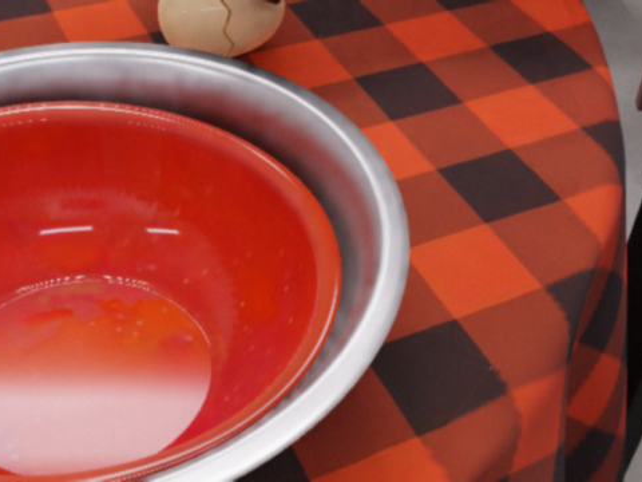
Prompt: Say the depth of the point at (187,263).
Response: 339 mm

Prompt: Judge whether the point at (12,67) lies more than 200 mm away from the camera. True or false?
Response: True

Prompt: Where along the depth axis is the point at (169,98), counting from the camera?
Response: 337 mm

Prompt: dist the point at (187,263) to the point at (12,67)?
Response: 93 mm

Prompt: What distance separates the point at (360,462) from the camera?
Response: 297 mm

